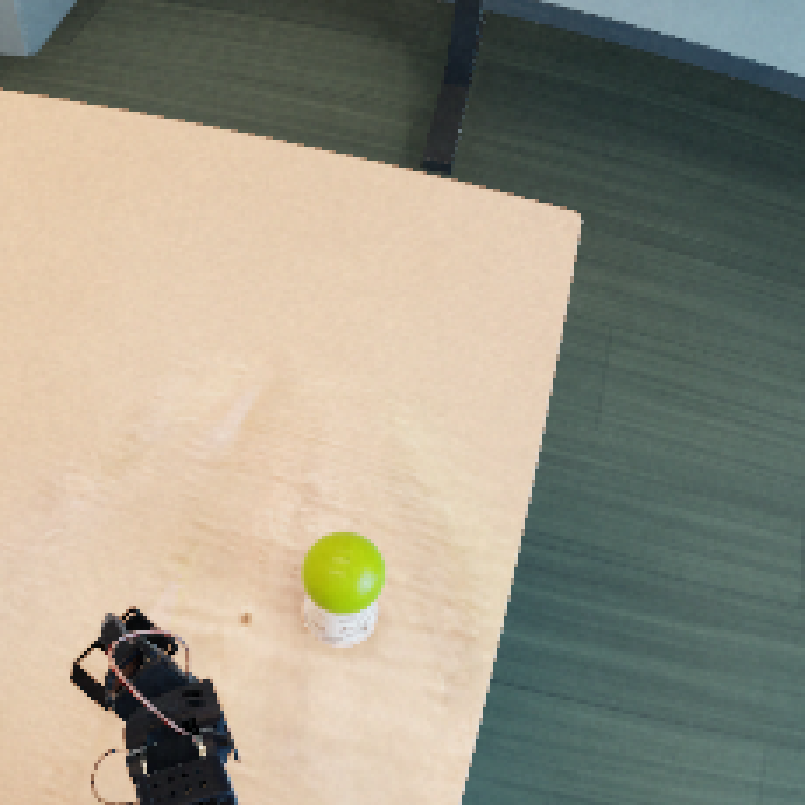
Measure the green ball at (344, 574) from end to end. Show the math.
True size ~ 5.9 cm
Endpoints: (301, 574), (385, 574)
Apparent size = 385 - 301 = 84 px
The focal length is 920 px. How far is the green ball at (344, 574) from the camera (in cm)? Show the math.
Depth = focal length * true size / apparent size = 920 * 5.9 / 84 = 64.6 cm
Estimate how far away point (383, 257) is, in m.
0.935
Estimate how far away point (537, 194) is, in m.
2.041
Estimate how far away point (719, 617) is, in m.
1.522
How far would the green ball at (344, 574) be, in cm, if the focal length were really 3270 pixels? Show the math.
Depth = focal length * true size / apparent size = 3270 * 5.9 / 84 = 229.7 cm
